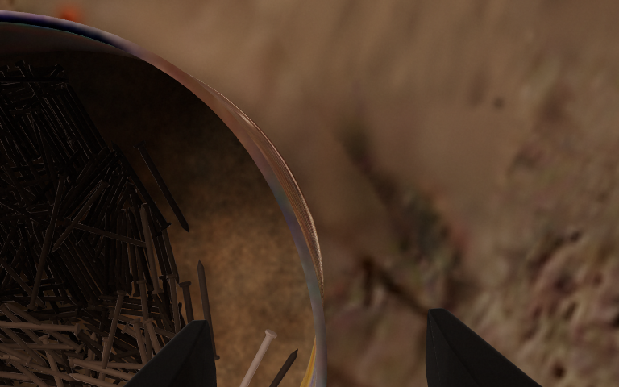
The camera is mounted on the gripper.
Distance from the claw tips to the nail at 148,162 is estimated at 2.2 inches.
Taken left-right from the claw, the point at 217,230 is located 0.9 inches to the left.
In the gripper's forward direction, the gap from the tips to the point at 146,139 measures 1.8 inches.
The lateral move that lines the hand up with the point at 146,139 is 1.5 inches to the left.
